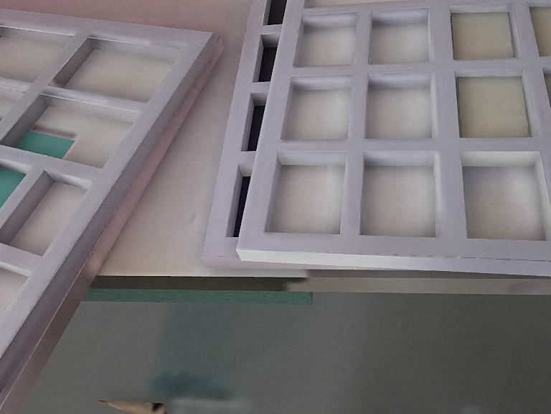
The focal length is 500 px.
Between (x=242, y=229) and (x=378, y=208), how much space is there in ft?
0.255

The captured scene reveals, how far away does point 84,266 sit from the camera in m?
0.297

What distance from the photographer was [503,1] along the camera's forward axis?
34.2 cm

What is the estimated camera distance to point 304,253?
0.262 meters

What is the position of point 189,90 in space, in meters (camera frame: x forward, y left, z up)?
(0.366, 0.063, 0.086)

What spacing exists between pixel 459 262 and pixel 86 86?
0.989 feet

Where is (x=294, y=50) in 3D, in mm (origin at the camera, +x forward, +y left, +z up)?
(350, -13, 110)

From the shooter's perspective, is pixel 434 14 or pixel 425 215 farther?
pixel 434 14

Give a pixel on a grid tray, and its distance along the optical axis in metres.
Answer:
[72, 300], 0.292 metres

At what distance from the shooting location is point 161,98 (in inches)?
13.61

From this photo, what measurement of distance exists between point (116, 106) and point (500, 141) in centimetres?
24.9

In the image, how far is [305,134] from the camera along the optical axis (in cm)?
32.3

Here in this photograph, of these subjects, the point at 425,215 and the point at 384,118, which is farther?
the point at 384,118

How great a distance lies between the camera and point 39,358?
0.276 metres

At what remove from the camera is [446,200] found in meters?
0.263

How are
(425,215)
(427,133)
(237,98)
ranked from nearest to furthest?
(425,215) → (427,133) → (237,98)

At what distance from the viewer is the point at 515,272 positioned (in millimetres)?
247

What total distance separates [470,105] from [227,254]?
17.2 centimetres
